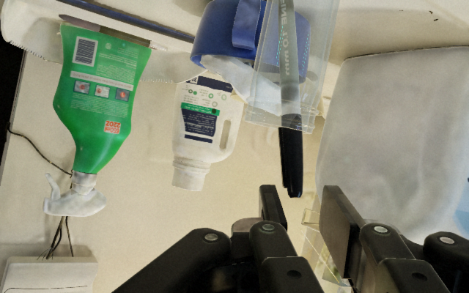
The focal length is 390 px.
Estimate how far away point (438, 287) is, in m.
0.09
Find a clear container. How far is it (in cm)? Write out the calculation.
Pixel: (294, 26)
Edge pixels: (256, 54), (326, 68)
Span in pixels = sqrt((326 - 256)**2 + (68 - 54)**2) = 71 px
True span ~ 4.3 cm
Distance from the camera = focal length * true span / span in pixels = 390 * 4.3 / 71 = 23.6 cm
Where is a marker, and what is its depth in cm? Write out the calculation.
Pixel: (294, 181)
Edge pixels: (290, 128), (292, 197)
Span in pixels = sqrt((292 - 290)**2 + (197 - 128)**2) = 69 px
True span ~ 4.0 cm
Distance from the camera = focal length * true span / span in pixels = 390 * 4.0 / 69 = 22.6 cm
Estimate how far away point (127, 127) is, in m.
0.56
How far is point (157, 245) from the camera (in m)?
1.00
